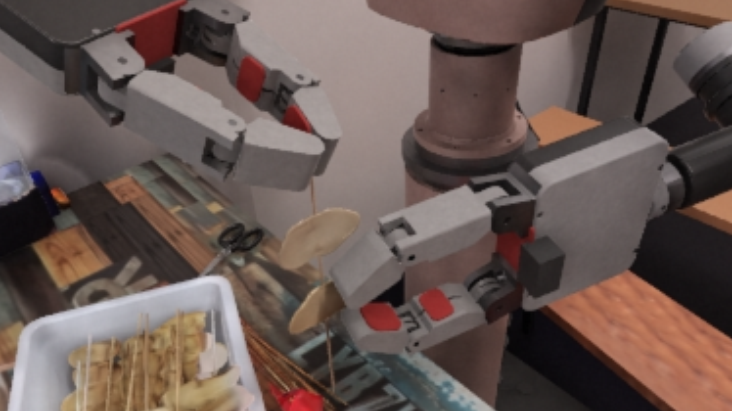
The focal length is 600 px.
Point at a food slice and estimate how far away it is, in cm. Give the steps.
Position in the image: (314, 229)
Endpoints: (278, 253), (360, 217)
Apparent size = √((360 - 278)² + (253 - 217)²) = 90 px
Real size ≈ 6.8 cm
Depth = focal length · real size / apparent size = 600 · 6.8 / 90 = 45.3 cm
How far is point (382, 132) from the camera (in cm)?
152.5
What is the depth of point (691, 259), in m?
1.800
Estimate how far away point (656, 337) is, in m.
1.072
